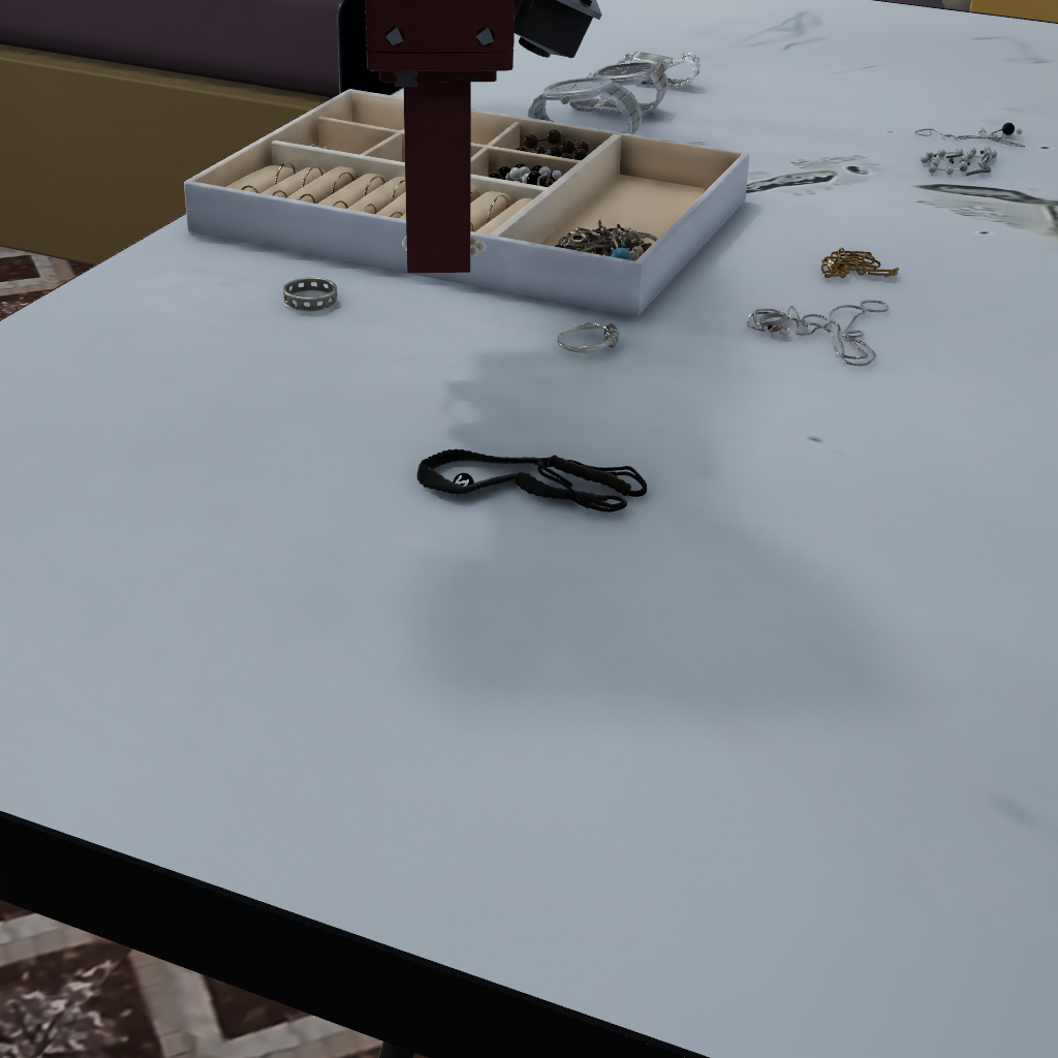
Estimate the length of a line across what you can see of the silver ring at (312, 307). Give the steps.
Real size ~ 2.2 cm
Opposite edges: (283, 293), (336, 293)
Size in pixels = 336 - 283 = 53 px
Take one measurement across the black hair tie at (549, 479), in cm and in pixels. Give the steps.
Real size ~ 7.8 cm
Opposite edges: (419, 464), (646, 491)
Size in pixels = sqrt((646 - 419)**2 + (491 - 464)**2) = 229 px
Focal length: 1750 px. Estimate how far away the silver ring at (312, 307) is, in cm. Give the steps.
Depth = focal length * real size / size in pixels = 1750 * 2.2 / 53 = 72.6 cm
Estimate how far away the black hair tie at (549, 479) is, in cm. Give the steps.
Depth = focal length * real size / size in pixels = 1750 * 7.8 / 229 = 59.6 cm
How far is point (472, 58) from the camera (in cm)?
51.8
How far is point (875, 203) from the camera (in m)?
0.835
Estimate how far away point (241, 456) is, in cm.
60.6
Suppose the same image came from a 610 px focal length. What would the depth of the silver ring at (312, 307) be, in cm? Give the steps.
Depth = focal length * real size / size in pixels = 610 * 2.2 / 53 = 25.3 cm
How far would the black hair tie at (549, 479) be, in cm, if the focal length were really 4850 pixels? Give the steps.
Depth = focal length * real size / size in pixels = 4850 * 7.8 / 229 = 165.2 cm
